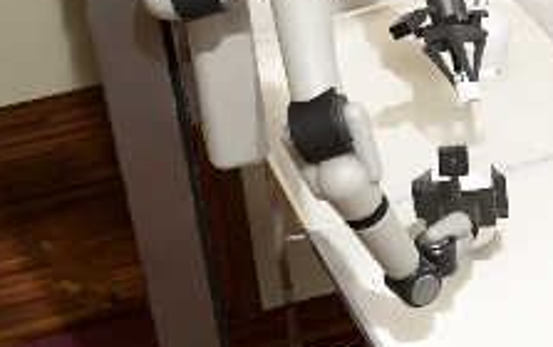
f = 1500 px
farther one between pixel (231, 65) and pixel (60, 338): pixel (60, 338)
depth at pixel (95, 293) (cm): 347
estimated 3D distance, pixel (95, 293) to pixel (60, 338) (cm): 17
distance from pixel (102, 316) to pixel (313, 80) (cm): 164
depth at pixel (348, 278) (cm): 229
